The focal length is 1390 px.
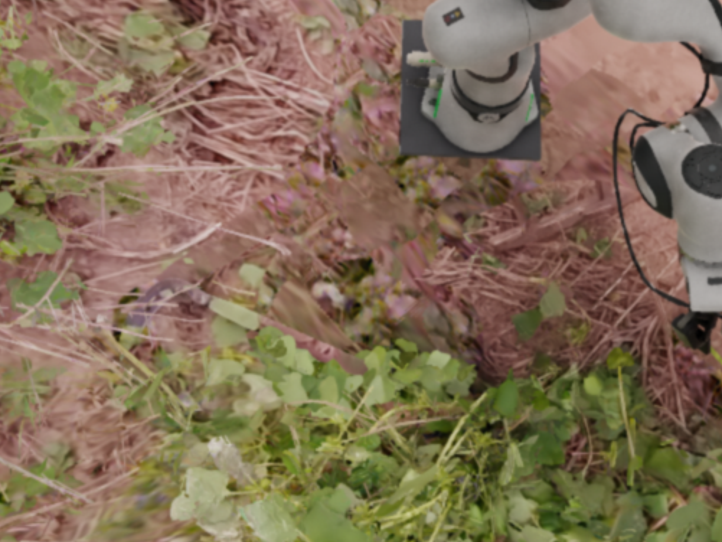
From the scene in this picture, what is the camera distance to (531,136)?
2.235m

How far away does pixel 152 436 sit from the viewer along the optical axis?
84.02 inches

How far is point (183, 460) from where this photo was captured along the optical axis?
2.076 metres

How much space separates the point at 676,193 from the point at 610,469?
69.1cm

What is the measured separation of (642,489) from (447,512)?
39.0 centimetres

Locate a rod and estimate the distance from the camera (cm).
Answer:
(224, 309), 219.4 cm

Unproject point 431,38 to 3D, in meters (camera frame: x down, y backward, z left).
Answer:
(-0.315, -1.886, -0.096)

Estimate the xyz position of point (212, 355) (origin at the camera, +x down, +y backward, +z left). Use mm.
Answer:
(131, -2141, 230)

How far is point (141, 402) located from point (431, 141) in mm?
617

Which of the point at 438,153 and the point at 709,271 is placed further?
the point at 438,153

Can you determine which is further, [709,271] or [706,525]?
[706,525]

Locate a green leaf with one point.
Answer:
(551,304)

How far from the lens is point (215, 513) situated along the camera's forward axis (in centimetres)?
190.1

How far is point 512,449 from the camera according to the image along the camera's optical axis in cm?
205.5

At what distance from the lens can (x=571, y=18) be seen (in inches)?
75.08

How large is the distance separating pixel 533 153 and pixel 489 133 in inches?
3.70

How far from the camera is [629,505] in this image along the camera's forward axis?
2179 mm

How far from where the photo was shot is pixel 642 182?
5.689 ft

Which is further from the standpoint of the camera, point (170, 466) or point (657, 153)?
point (170, 466)
